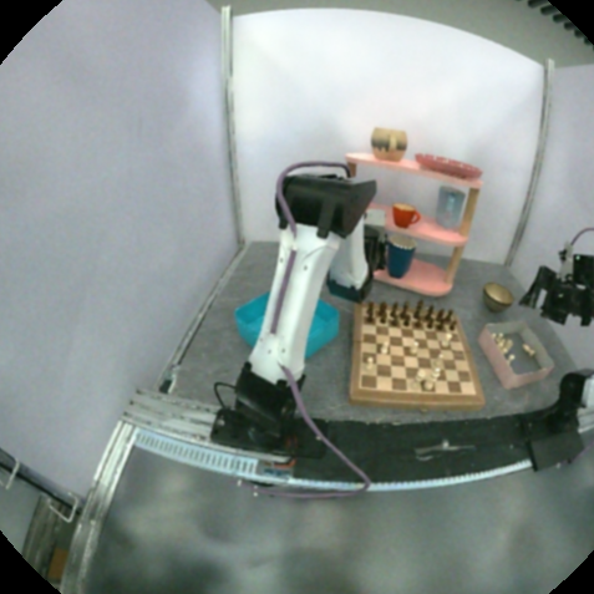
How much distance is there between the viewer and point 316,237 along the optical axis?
0.934 ft

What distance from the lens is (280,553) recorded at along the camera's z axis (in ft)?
0.826

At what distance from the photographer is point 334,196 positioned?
10.63 inches

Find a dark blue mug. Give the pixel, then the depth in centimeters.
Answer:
(395, 259), 71.1 centimeters

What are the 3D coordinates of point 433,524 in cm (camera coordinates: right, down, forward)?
(21.0, 35.6, 26.2)

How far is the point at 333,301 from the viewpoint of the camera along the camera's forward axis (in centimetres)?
71.9

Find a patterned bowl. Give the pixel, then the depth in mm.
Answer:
(496,297), 691 mm

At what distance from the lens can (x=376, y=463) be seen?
36.6 centimetres

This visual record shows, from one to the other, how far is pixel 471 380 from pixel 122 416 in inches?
28.91

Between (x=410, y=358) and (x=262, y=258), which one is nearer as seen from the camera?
(x=410, y=358)

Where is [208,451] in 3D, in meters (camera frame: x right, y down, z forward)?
(-0.156, 0.269, 0.390)

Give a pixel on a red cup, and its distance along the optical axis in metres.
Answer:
(402,217), 0.623 metres

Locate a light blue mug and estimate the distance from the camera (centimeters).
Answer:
(450,203), 59.0 centimeters

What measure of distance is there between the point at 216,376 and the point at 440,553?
1.763ft

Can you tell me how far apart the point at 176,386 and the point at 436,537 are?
562 millimetres

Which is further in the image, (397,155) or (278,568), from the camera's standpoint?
(397,155)

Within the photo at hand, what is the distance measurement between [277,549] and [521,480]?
44.5cm

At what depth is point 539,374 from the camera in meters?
0.425

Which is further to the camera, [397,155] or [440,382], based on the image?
[397,155]

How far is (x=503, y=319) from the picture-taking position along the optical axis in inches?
24.99

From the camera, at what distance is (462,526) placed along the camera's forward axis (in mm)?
246
